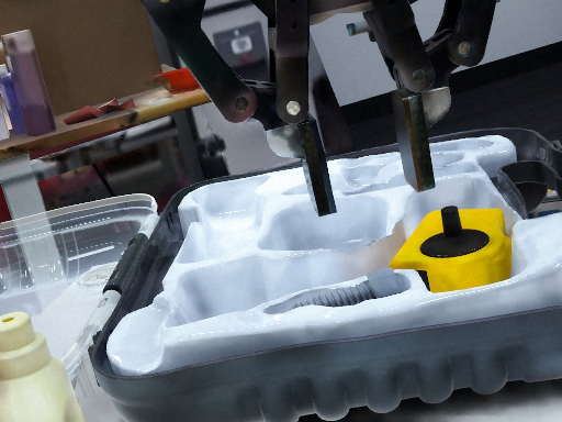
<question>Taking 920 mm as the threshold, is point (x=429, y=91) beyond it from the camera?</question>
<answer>no</answer>
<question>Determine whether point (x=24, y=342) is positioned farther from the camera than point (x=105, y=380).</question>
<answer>no</answer>
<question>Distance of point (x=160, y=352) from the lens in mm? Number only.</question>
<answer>406</answer>
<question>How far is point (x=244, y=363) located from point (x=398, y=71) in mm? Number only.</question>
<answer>123</answer>
